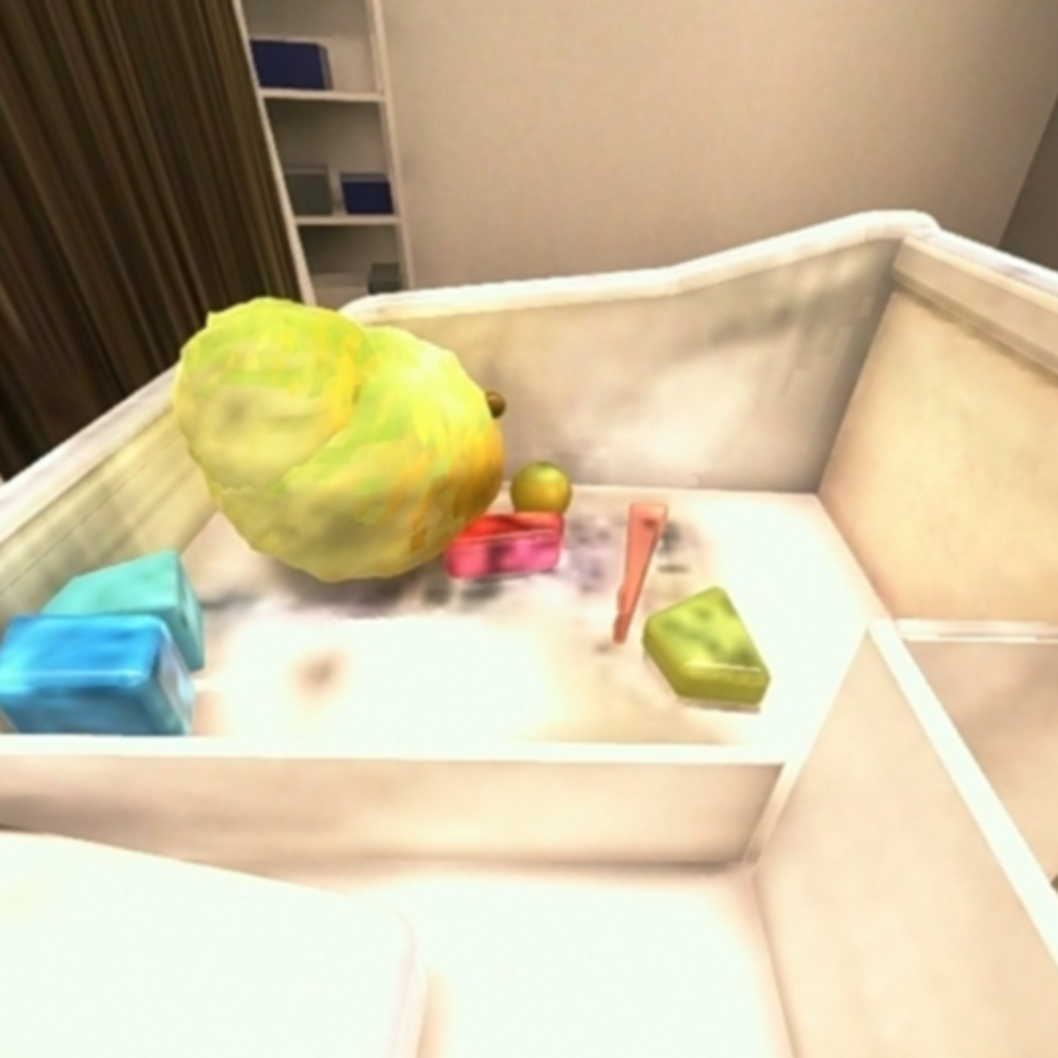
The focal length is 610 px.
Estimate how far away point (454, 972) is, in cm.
6.5
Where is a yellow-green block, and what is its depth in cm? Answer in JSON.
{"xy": [690, 664], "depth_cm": 9.2}
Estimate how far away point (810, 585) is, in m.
0.122
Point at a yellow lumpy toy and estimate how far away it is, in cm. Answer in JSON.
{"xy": [330, 456], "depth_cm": 9.2}
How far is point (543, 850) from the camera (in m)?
0.073
